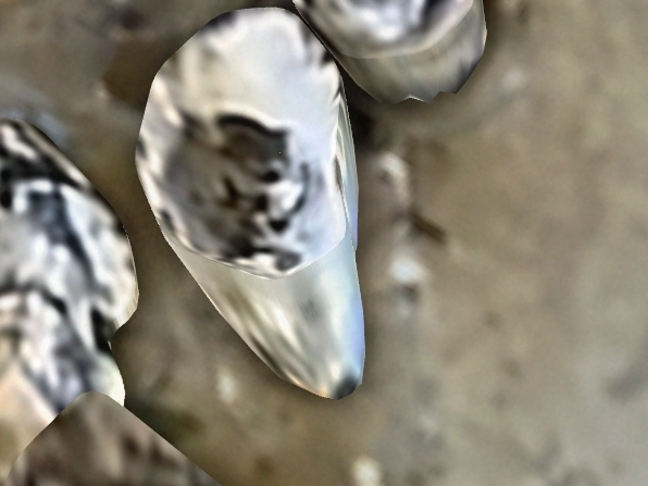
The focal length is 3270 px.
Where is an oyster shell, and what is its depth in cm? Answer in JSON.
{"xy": [204, 145], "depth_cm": 60.8}
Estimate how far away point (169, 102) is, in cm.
60.8
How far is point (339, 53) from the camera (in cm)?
61.7
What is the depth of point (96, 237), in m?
0.609
